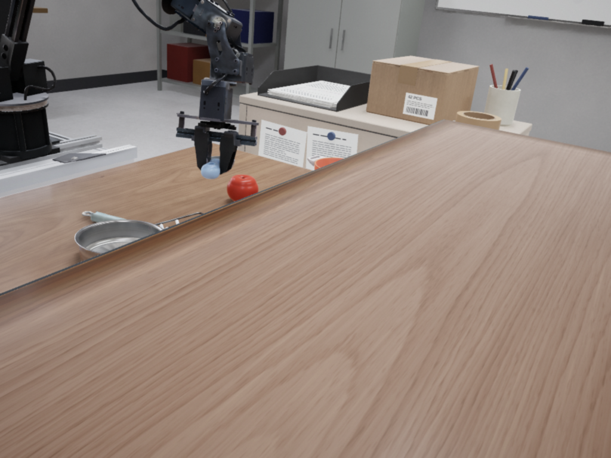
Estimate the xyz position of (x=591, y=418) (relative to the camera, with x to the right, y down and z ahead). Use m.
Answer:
(0.159, 0.105, 0.314)

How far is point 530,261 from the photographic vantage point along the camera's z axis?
0.500 metres

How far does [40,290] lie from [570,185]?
2.067ft

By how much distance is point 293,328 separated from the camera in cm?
37.0

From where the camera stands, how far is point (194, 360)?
13.00 inches

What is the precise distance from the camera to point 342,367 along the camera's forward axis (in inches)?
13.27

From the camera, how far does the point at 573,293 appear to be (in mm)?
451

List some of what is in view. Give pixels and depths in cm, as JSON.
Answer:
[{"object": "scoop", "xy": [210, 172], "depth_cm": 67.0}]

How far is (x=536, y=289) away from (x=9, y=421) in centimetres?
37.5

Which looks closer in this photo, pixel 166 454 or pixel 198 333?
pixel 166 454

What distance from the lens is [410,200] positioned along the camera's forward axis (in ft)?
2.034

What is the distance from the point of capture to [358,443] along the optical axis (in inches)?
11.07

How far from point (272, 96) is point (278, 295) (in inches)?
48.85

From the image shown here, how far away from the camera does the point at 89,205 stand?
771mm

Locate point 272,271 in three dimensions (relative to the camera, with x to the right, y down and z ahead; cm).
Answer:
(-2.6, 3.3, 44.0)

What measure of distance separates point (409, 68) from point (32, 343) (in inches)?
49.38

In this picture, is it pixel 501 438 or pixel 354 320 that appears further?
pixel 354 320

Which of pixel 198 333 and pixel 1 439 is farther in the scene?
pixel 198 333
